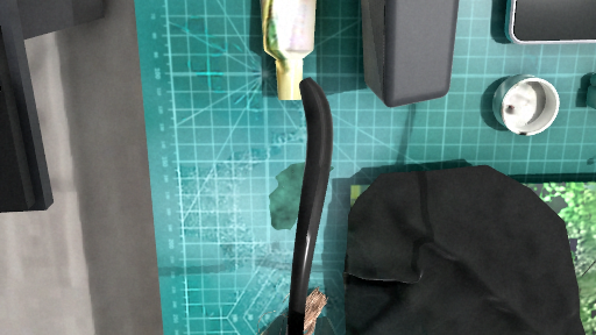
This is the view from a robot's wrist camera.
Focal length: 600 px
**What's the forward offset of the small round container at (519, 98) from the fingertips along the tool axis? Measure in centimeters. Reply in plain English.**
In the pointing direction, the distance still to close between the jaws and the small round container at (519, 98) is 19.5 cm.

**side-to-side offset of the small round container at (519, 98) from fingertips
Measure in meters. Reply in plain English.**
The horizontal offset in the image from the tool tip to the small round container at (519, 98) is 0.107 m right.

